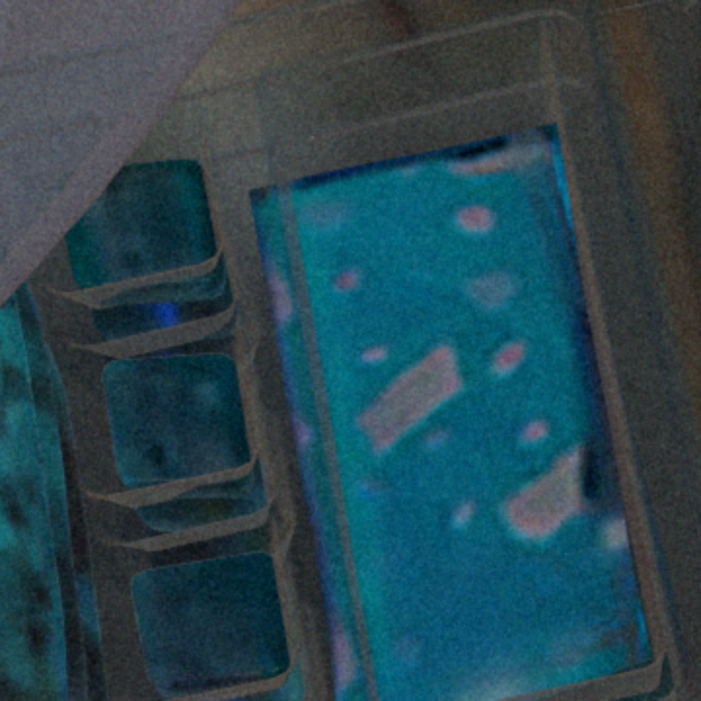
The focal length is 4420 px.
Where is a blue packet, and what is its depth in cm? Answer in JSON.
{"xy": [429, 386], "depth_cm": 55.6}
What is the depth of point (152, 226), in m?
0.57
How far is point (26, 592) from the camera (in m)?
0.55
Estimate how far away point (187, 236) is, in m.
0.57
